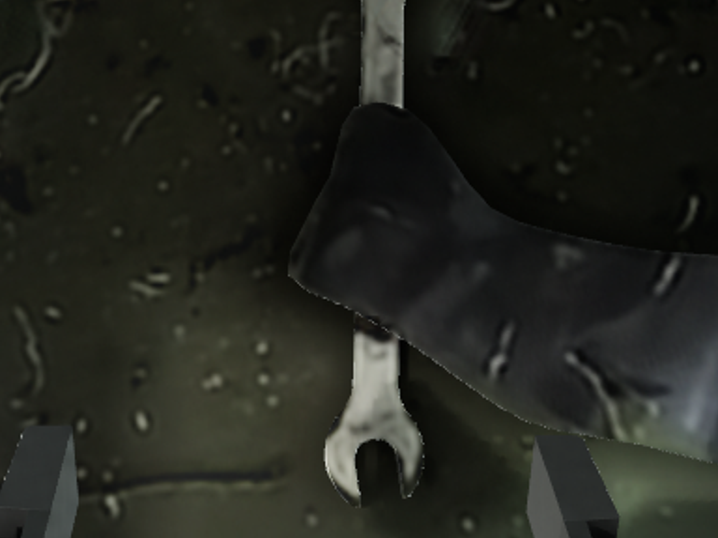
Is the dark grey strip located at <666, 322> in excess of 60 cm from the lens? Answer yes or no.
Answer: No
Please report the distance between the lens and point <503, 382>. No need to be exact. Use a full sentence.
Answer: Point <503, 382> sits 27 cm from the camera.
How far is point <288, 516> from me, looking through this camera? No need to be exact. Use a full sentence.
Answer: Judging by eye, point <288, 516> is 27 cm from the camera.
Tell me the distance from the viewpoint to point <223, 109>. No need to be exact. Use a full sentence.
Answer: Relative to the camera, point <223, 109> sits at a depth of 29 cm.
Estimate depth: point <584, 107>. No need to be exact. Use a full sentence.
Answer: From the lens, point <584, 107> is about 29 cm away.
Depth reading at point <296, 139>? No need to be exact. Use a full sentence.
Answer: Judging by eye, point <296, 139> is 29 cm from the camera.
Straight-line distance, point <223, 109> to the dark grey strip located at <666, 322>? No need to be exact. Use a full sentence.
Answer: In the real scene, point <223, 109> and the dark grey strip located at <666, 322> are separated by 12 cm, point to point.
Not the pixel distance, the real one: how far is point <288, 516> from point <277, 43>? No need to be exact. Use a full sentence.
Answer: As the crow flies, point <288, 516> to point <277, 43> is 12 cm.
